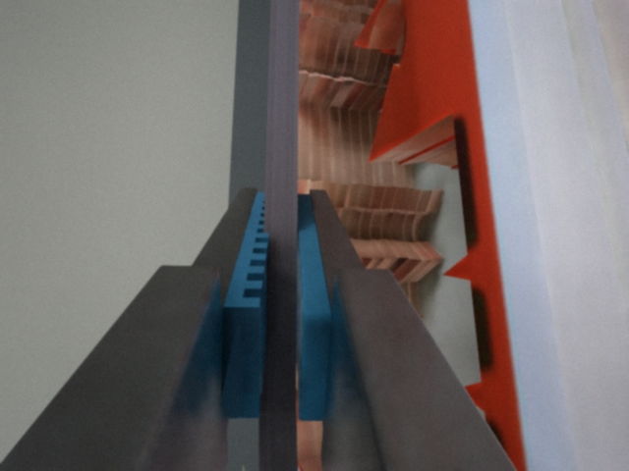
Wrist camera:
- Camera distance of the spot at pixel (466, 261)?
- It's roughly 9.0 centimeters from the lens.
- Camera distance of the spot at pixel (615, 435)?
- It's roughly 6.3 centimeters from the lens.
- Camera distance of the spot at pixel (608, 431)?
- It's roughly 6.3 centimeters from the lens.
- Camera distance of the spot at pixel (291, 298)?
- It's roughly 6.1 centimeters from the lens.
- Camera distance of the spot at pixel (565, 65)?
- It's roughly 8.1 centimeters from the lens.
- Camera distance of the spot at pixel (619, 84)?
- It's roughly 8.7 centimeters from the lens.
